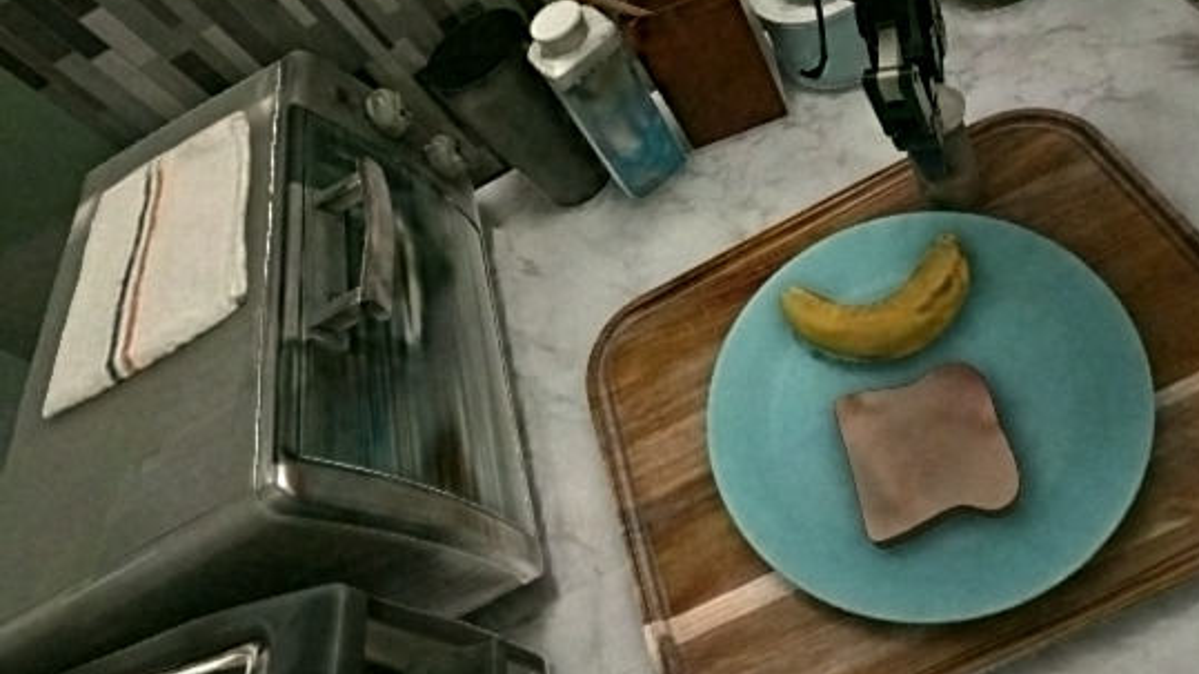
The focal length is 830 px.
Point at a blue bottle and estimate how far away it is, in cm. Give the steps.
Position in the image: (612, 116)
Endpoints: (578, 127), (642, 80)
Apparent size = √((642 - 578)² + (127 - 80)²) = 79 px
Actual size ≈ 6.3 cm
Depth = focal length · actual size / apparent size = 830 · 6.3 / 79 = 66.2 cm
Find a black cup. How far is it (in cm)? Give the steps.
Position in the image: (499, 83)
Endpoints: (453, 28), (607, 182)
Apparent size = √((607 - 453)² + (182 - 28)²) = 218 px
Actual size ≈ 17.6 cm
Depth = focal length · actual size / apparent size = 830 · 17.6 / 218 = 67.0 cm
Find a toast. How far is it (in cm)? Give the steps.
Position in the image: (953, 468)
Endpoints: (852, 473), (1005, 432)
Apparent size = √((1005 - 852)² + (473 - 432)²) = 158 px
Actual size ≈ 8.7 cm
Depth = focal length · actual size / apparent size = 830 · 8.7 / 158 = 45.7 cm
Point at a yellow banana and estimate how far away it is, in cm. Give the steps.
Position in the image: (919, 301)
Endpoints: (801, 336), (967, 280)
Apparent size = √((967 - 801)² + (336 - 280)²) = 175 px
Actual size ≈ 10.7 cm
Depth = focal length · actual size / apparent size = 830 · 10.7 / 175 = 50.7 cm
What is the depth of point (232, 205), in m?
0.517
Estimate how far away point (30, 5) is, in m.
0.580
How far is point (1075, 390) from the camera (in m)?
0.465
